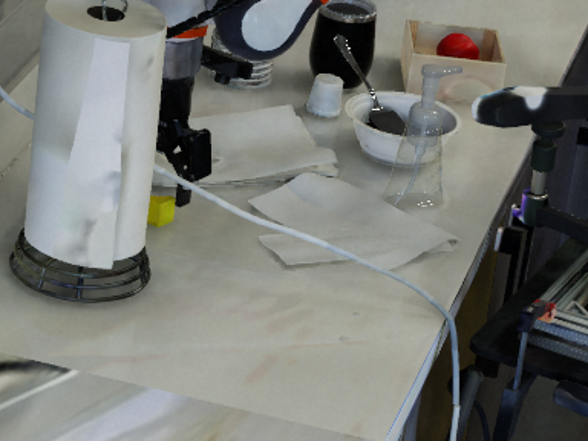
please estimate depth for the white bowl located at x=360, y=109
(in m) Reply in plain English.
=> Relative to the camera, the white bowl located at x=360, y=109 sits at a depth of 3.95 m.
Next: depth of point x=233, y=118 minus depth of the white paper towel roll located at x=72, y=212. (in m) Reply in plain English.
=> The depth of point x=233, y=118 exceeds that of the white paper towel roll located at x=72, y=212 by 0.54 m.
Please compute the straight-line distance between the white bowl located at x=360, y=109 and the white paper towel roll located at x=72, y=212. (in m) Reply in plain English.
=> A string stretched from the white bowl located at x=360, y=109 to the white paper towel roll located at x=72, y=212 would measure 0.67 m.
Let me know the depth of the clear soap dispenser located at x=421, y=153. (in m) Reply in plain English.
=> The clear soap dispenser located at x=421, y=153 sits 3.76 m from the camera.
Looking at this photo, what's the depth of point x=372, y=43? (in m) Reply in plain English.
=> The estimated depth of point x=372, y=43 from the camera is 4.09 m.
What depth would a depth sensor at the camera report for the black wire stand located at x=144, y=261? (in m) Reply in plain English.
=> The camera is separated from the black wire stand located at x=144, y=261 by 3.53 m.
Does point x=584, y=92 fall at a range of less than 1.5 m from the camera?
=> no
